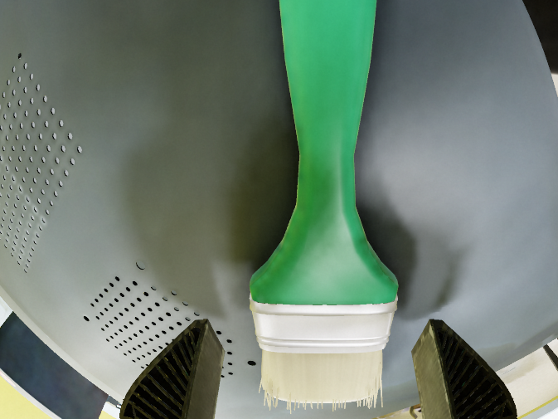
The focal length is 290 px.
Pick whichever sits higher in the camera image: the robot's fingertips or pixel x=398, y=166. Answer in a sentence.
In the camera image, pixel x=398, y=166 appears higher than the robot's fingertips.
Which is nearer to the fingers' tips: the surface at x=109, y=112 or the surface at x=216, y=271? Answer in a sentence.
The surface at x=216, y=271 sits closer.
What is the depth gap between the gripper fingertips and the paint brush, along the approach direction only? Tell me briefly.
Roughly 1 cm.
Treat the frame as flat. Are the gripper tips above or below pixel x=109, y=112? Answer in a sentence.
The gripper tips appear below pixel x=109, y=112 in the frame.
